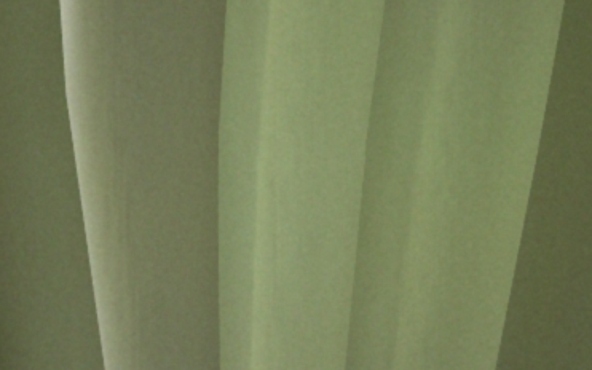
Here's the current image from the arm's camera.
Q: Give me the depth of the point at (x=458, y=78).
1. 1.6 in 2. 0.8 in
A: 2.
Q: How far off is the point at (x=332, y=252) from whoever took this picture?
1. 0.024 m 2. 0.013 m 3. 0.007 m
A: 1.
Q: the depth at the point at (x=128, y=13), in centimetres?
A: 2.2 cm
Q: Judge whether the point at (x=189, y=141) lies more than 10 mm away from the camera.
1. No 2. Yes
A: 2.
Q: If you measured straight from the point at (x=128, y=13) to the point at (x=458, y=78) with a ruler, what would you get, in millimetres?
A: 8 mm
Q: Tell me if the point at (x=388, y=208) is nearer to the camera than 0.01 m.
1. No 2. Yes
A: 1.
